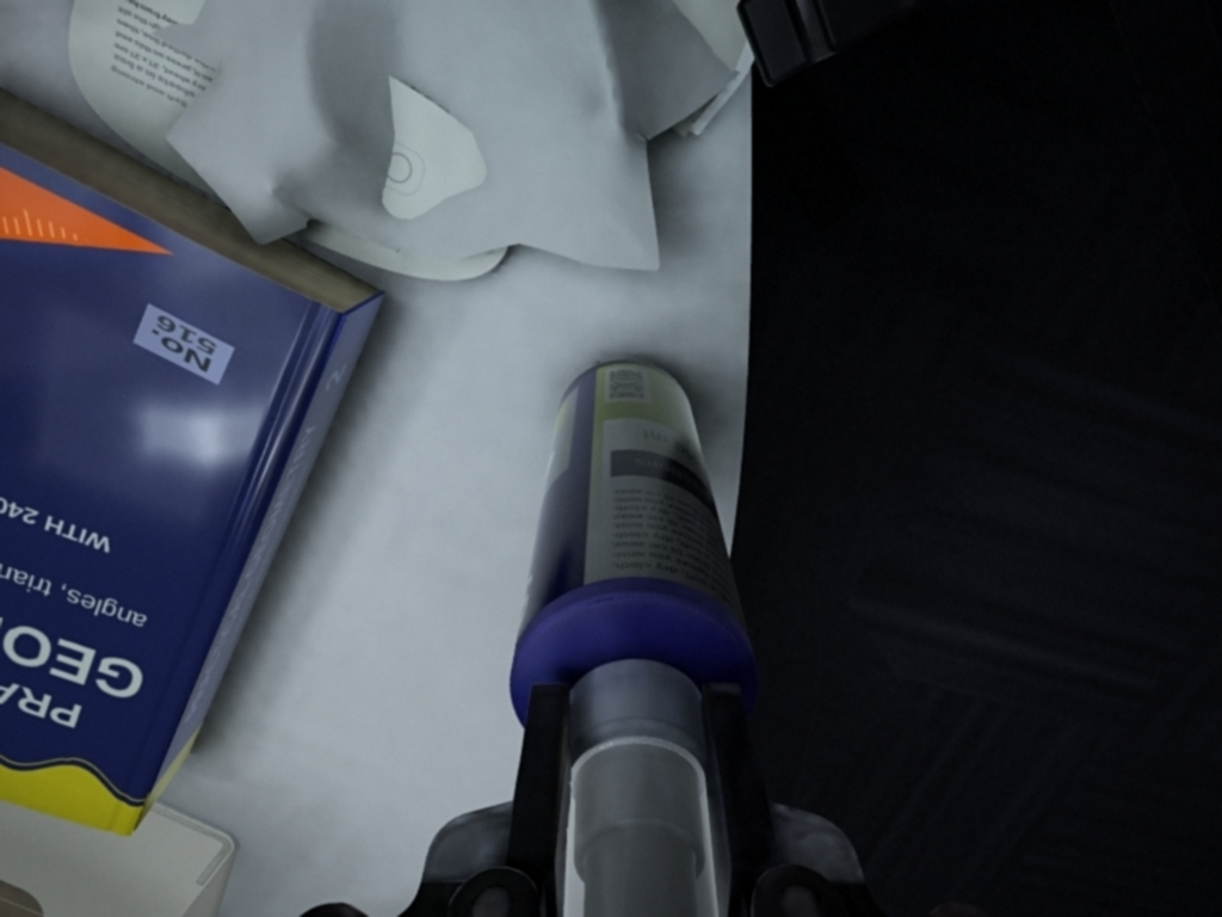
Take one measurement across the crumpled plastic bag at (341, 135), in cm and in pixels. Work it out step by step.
Real size ≈ 14.9 cm
Endpoints: (166, 135), (656, 135)
Size in pixels = 656 - 166 = 490 px
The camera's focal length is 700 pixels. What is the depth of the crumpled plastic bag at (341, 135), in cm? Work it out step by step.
Depth = focal length * real size / size in pixels = 700 * 14.9 / 490 = 21.3 cm
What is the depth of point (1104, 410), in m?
1.05
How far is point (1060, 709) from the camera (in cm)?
127.2
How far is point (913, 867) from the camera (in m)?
1.42
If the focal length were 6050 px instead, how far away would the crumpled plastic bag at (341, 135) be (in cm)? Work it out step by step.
Depth = focal length * real size / size in pixels = 6050 * 14.9 / 490 = 184.0 cm
